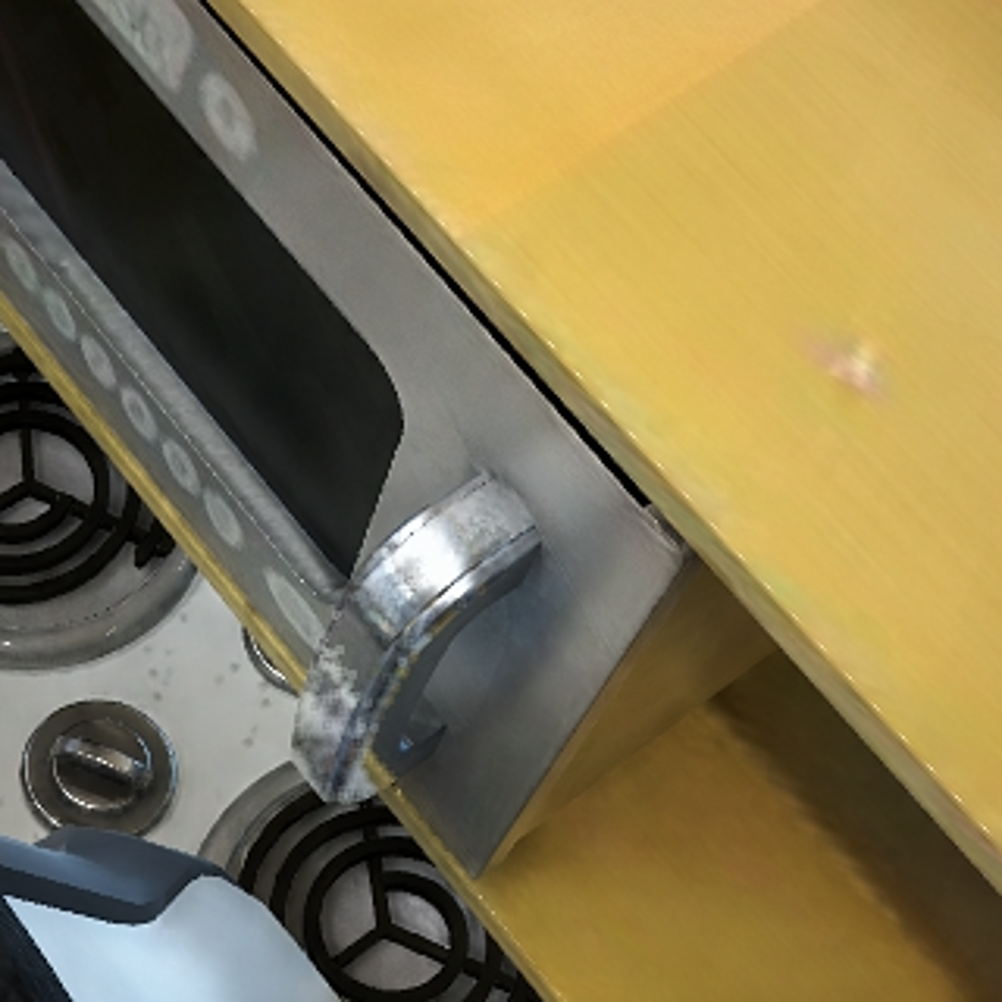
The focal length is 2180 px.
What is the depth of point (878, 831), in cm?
51.2
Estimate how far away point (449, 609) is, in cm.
37.8
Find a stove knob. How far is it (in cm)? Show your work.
Pixel: (104, 753)
Edge pixels: (64, 732), (137, 806)
Size in the image = sqrt((137 - 64)**2 + (806 - 732)**2) = 104 px
True size ~ 3.5 cm
Distance = focal length * true size / size in the image = 2180 * 3.5 / 104 = 73.4 cm
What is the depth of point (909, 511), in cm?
34.3
